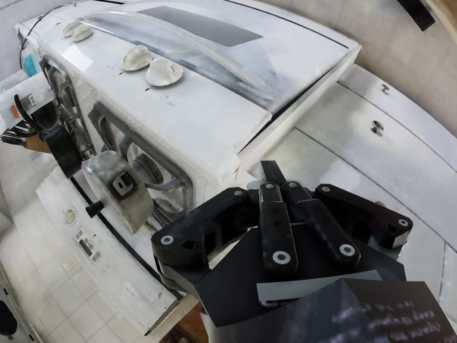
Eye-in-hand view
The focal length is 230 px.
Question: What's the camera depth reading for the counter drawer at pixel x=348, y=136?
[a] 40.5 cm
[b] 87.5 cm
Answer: [a]

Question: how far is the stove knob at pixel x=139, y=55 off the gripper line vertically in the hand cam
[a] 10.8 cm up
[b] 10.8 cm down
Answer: [a]

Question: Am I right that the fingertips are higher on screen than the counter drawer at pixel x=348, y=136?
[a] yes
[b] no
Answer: [b]

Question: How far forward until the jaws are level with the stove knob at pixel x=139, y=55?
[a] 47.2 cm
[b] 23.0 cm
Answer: [b]

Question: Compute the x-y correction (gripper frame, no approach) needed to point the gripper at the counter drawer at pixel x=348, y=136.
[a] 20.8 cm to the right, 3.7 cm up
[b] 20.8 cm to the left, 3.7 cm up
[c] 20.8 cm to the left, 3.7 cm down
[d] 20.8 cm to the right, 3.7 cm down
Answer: [d]

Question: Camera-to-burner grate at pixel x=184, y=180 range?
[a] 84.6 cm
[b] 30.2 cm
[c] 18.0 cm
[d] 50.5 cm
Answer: [b]

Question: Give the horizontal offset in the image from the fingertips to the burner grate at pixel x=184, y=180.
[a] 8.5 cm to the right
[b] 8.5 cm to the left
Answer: [b]

